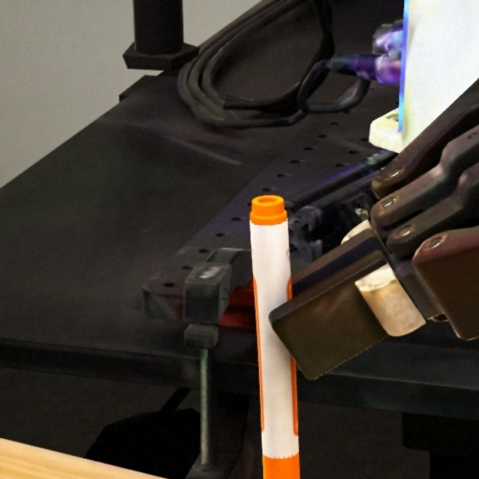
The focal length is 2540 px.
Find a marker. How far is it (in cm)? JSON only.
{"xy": [271, 354], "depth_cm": 70.7}
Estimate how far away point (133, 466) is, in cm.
130.3
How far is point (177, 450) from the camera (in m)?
1.296
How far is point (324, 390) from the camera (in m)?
1.128
